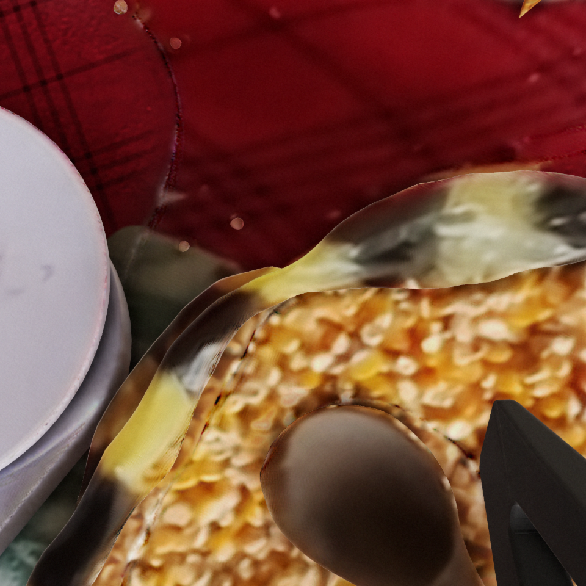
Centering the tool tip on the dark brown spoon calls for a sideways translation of 0.043m right.
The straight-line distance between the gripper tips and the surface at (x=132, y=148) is 0.228m.
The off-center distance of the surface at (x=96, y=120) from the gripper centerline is 0.052m left.
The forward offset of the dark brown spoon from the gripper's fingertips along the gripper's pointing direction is 0.088m.
